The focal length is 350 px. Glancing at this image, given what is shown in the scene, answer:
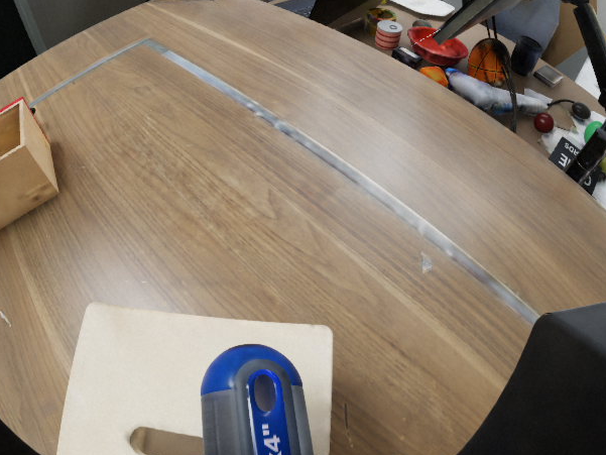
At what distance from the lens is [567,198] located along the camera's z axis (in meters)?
0.401

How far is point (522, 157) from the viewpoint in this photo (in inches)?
17.09

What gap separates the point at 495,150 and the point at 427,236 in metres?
0.198

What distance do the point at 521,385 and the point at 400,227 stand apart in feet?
1.156

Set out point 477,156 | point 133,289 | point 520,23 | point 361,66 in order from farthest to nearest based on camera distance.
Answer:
1. point 520,23
2. point 361,66
3. point 477,156
4. point 133,289

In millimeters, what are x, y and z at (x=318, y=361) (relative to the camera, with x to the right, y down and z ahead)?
(9, 71, 178)

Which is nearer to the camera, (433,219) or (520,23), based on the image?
(433,219)

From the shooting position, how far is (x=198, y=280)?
0.317 meters

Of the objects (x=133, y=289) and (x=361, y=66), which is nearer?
(x=133, y=289)

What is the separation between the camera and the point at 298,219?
1.177 ft

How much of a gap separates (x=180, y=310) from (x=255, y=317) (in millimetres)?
69

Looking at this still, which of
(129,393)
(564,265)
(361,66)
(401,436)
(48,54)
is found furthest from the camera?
(48,54)

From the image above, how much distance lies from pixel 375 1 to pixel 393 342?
88.6 centimetres

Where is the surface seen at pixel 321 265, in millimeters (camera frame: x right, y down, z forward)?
(17, 36, 332)

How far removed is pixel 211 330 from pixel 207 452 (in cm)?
9.9

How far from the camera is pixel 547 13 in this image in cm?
116.7

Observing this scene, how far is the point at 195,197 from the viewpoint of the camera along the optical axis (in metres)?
0.368

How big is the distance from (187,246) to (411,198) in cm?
24.6

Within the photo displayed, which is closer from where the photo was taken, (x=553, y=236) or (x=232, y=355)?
(x=232, y=355)

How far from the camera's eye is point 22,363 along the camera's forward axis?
0.826 feet

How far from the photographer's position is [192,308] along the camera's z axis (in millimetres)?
302

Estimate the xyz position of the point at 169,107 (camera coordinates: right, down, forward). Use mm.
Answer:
(-184, -168, 449)

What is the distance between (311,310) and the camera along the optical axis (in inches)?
12.13
